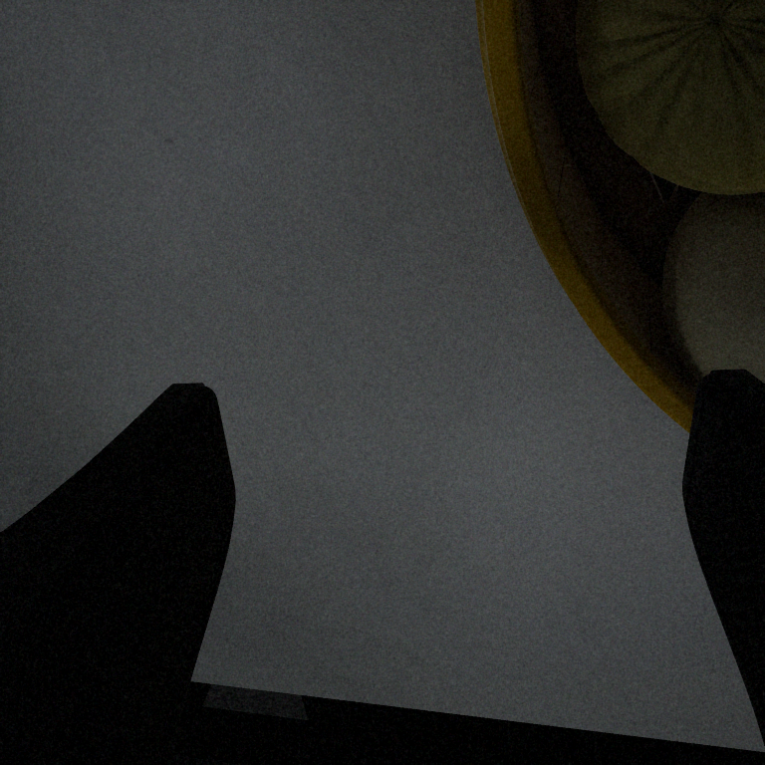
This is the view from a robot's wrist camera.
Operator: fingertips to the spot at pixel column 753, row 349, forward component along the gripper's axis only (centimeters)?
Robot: 3.3
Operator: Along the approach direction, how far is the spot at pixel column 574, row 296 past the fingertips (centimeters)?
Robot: 3.9
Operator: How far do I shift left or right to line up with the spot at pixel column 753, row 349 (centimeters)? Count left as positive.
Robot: -5.2
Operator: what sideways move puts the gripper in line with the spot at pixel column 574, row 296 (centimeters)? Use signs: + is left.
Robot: -2.2
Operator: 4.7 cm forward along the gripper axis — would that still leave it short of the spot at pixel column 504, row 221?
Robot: yes
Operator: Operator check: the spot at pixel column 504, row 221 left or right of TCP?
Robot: right
